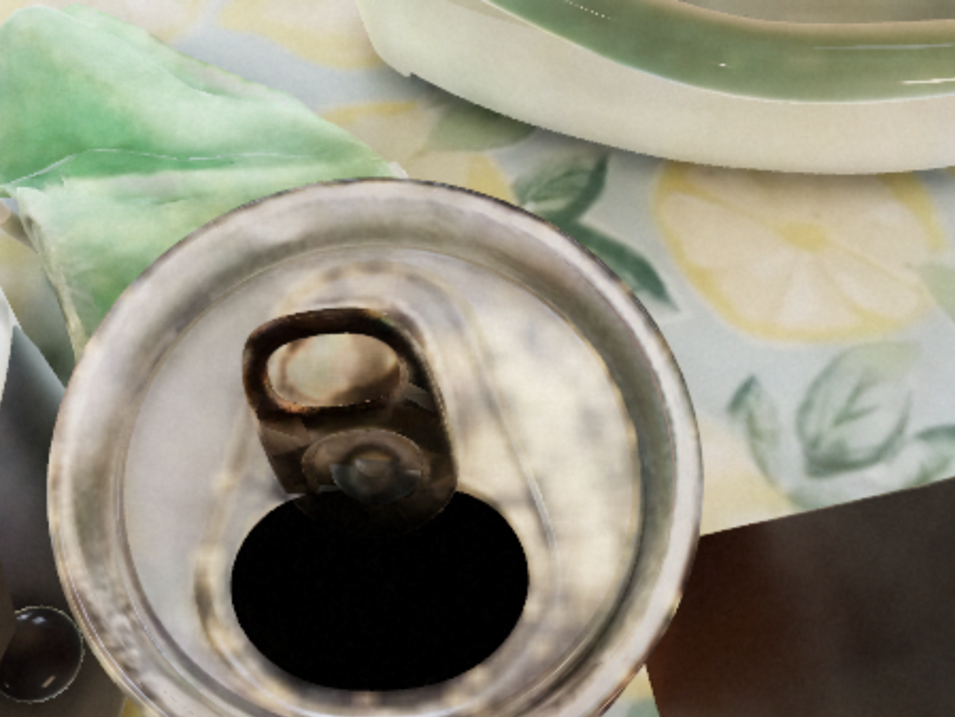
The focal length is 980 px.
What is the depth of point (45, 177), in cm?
22.4
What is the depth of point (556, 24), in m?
0.188
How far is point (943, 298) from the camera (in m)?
0.259
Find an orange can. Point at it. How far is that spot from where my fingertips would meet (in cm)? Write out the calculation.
Where the fingertips would meet: pixel (323, 584), depth ≈ 11.4 cm
Orange can: pixel (309, 535), depth ≈ 9.6 cm
Ahead = object depth − fingertip depth = 9.6 − 11.4 = -1.8 cm
Right of the fingertips ≈ 0.0 cm
Down from the fingertips ≈ -0.8 cm
Total distance = √(ahead² + right² + down²) = √((-1.8)² + 0.0² + (-0.8)²) = 2.0 cm
